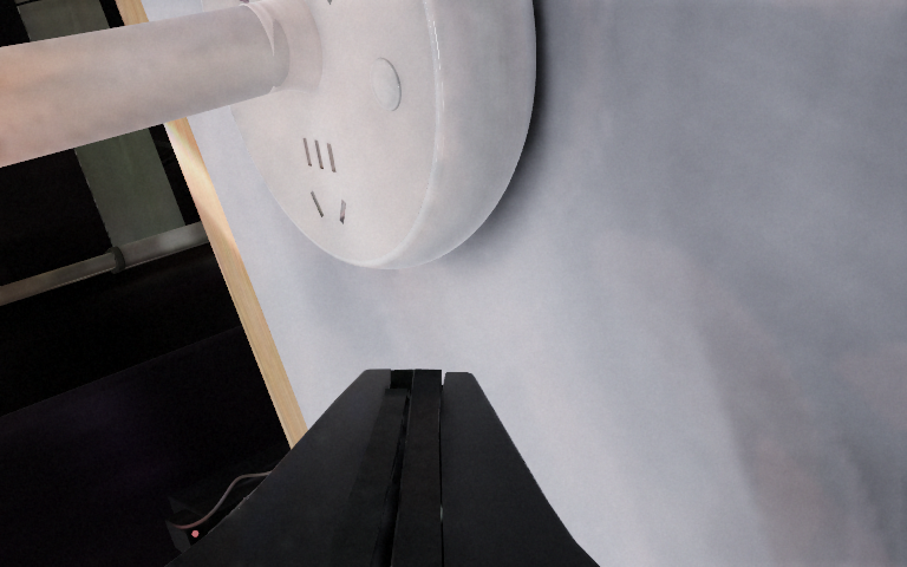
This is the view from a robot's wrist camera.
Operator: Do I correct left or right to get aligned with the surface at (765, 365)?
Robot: right
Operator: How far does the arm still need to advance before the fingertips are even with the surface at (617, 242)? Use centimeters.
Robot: 9.2 cm
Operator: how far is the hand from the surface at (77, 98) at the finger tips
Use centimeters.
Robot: 11.8 cm
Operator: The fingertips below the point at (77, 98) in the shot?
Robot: yes
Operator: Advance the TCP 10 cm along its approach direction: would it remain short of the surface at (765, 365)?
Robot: no
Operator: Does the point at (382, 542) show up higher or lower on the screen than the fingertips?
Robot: lower
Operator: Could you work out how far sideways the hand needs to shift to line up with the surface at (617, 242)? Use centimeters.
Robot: right: 3.9 cm
